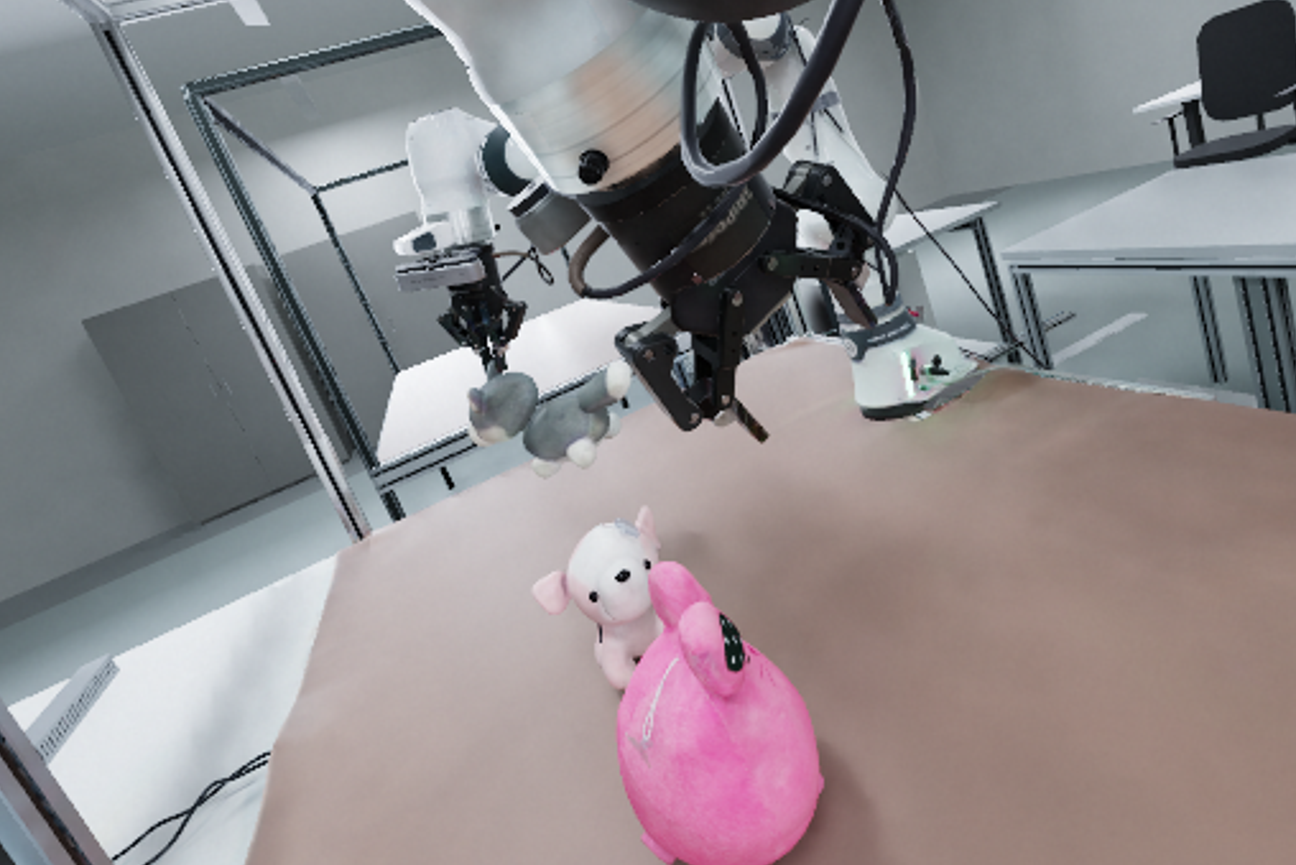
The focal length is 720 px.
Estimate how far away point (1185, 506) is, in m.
0.76
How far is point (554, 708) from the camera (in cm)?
80.3
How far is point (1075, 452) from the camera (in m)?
0.93
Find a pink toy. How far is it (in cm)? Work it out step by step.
Position in the image: (682, 708)
Edges: (617, 734), (800, 697)
Apparent size = √((800 − 617)² + (734 − 697)²) = 187 px
Physical size ≈ 14.6 cm
Depth = focal length × physical size / apparent size = 720 × 14.6 / 187 = 56.2 cm
